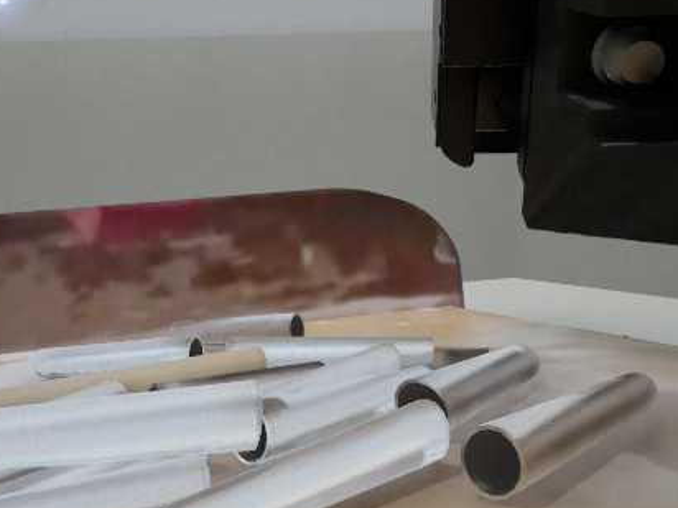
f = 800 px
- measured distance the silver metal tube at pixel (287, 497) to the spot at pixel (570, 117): 5 cm
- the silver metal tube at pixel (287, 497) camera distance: 8 cm
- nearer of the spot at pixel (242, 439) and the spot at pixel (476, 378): the spot at pixel (242, 439)
